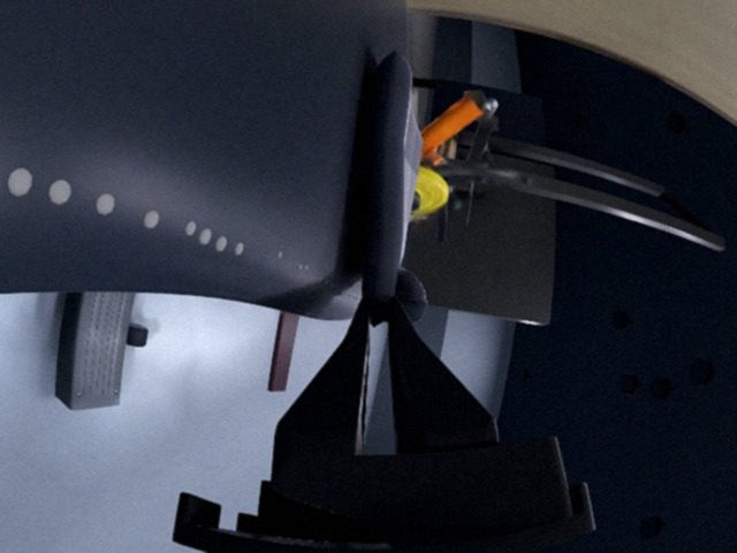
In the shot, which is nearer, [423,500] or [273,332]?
[423,500]

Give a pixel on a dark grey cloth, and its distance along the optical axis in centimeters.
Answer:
(395, 125), 11.7 centimeters

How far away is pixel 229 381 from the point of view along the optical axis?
84.4cm

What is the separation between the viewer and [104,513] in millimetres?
345

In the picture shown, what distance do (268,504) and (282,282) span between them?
0.259 feet

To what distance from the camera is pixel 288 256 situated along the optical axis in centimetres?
8.8

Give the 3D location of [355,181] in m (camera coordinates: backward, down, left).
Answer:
(-0.137, -0.042, 0.006)

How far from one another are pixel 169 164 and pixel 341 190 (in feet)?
0.284

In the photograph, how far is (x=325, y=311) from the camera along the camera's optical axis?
150mm

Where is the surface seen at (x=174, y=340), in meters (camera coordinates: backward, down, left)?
(-0.595, 0.138, 0.420)

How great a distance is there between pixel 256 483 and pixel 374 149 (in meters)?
1.390

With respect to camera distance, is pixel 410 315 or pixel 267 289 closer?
pixel 267 289

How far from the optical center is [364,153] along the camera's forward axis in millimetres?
144

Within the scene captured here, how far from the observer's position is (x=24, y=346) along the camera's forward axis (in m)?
0.246

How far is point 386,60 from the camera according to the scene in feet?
0.363

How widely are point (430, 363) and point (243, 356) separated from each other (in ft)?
3.092

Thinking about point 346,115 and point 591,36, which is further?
point 591,36

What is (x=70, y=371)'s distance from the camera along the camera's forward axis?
11.52 inches
